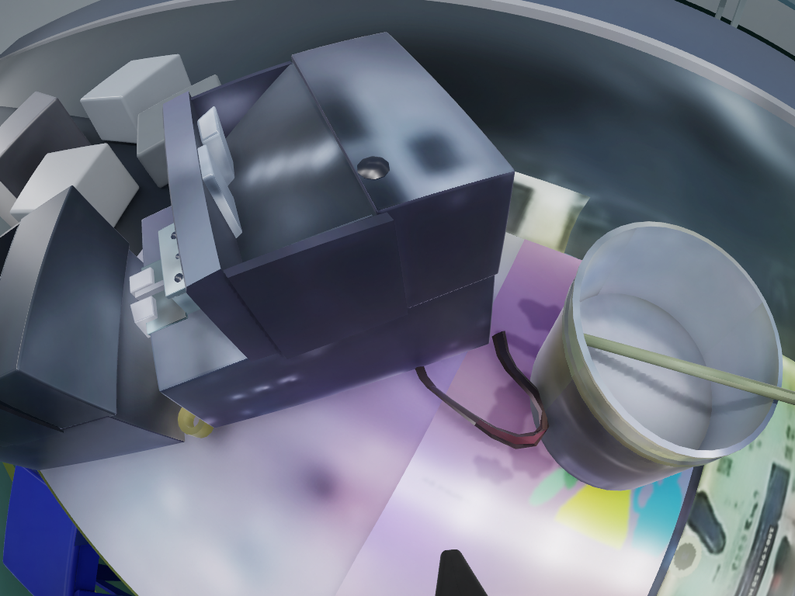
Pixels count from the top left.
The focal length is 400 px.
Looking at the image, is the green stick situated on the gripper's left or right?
right
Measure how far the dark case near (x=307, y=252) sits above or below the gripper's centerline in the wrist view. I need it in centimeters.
up by 7.4
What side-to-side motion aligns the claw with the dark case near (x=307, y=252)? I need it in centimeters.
left by 4.5
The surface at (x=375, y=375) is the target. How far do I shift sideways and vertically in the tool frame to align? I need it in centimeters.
left by 2.8 / down by 2.4
